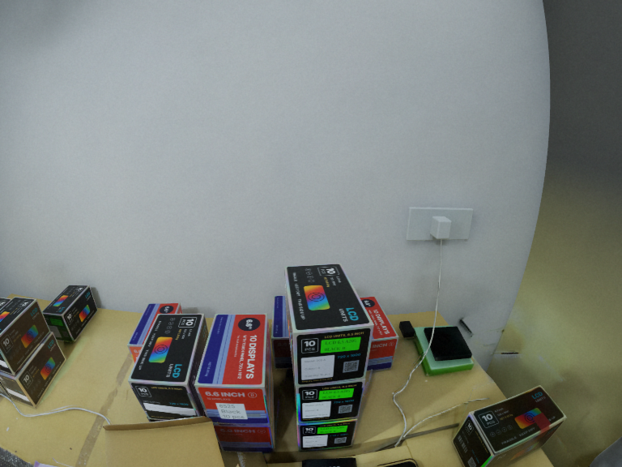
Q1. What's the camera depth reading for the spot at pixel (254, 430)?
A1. From the lens, the spot at pixel (254, 430) is about 14.7in away.

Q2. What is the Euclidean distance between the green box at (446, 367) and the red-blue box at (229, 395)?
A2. The estimated distance from the red-blue box at (229, 395) to the green box at (446, 367) is 18.9in.

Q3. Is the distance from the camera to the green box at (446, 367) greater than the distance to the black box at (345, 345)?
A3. yes

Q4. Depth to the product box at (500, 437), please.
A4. In this image, the depth of the product box at (500, 437) is roughly 12.0in.

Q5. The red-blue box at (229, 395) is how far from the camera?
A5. The distance between the lens and the red-blue box at (229, 395) is 13.4in.

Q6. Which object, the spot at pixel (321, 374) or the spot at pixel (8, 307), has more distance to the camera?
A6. Between the spot at pixel (321, 374) and the spot at pixel (8, 307), the greater distance from the camera belongs to the spot at pixel (8, 307).

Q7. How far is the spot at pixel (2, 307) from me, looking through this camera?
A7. In camera coordinates, the spot at pixel (2, 307) has a depth of 15.5in.

